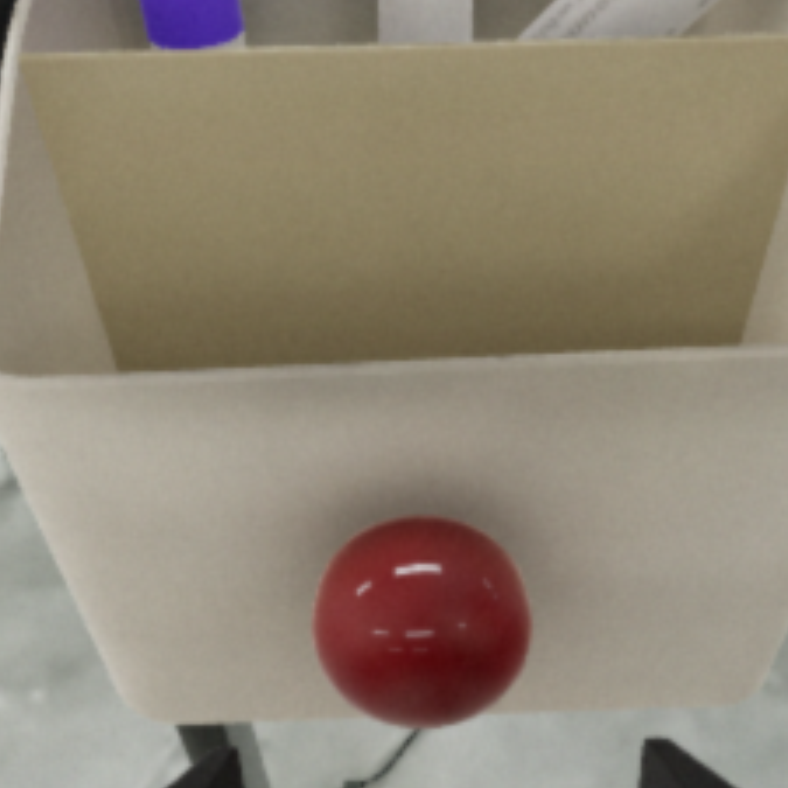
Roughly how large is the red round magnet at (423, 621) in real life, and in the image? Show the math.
Actual size ≈ 2.9 cm
Edges: (312, 621), (531, 621)
Apparent size = 531 - 312 = 219 px
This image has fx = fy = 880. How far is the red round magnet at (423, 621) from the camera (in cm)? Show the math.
Depth = focal length * actual size / apparent size = 880 * 2.9 / 219 = 11.7 cm
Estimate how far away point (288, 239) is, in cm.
14.7
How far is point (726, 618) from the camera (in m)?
0.140
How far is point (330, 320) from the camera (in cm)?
15.8
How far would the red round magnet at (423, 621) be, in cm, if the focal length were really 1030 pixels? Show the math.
Depth = focal length * actual size / apparent size = 1030 * 2.9 / 219 = 13.6 cm
